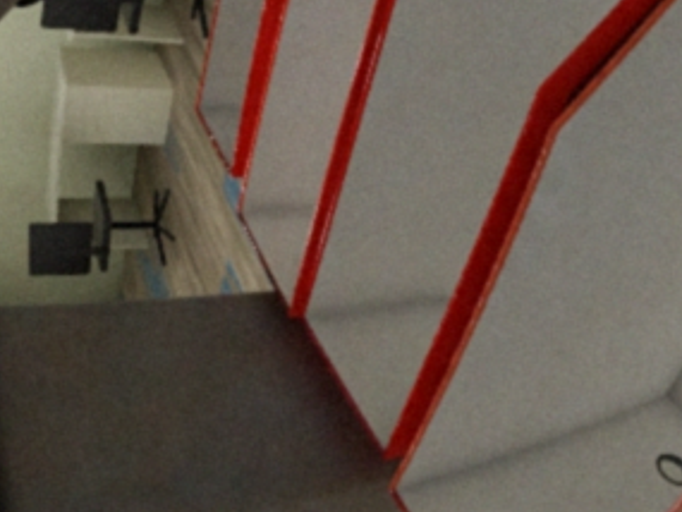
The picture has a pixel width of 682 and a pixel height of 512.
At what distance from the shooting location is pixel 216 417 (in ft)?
1.232

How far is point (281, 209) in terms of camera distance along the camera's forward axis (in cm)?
52.4

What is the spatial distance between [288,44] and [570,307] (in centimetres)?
25.5

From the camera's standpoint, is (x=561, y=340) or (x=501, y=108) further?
(x=501, y=108)

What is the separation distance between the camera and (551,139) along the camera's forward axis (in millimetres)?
223

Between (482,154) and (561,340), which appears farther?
(482,154)

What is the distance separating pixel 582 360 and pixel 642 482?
0.108 metres

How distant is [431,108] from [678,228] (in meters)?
0.146

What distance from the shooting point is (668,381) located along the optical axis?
1.430 ft

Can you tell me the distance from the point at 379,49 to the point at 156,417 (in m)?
0.233

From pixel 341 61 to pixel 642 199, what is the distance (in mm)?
253

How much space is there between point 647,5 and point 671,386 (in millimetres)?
320

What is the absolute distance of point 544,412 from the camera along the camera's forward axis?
361mm

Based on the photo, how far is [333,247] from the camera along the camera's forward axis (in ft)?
1.285

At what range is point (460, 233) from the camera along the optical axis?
43.3 centimetres

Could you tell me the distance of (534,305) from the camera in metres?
0.282

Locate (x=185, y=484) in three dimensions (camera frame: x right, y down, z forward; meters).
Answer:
(-0.082, 0.121, 0.336)

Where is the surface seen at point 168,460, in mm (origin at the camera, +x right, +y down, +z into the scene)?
(-92, 111, 342)

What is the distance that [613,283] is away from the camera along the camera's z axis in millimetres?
305

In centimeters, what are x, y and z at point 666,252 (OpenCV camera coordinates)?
(16.4, 0.2, 31.3)
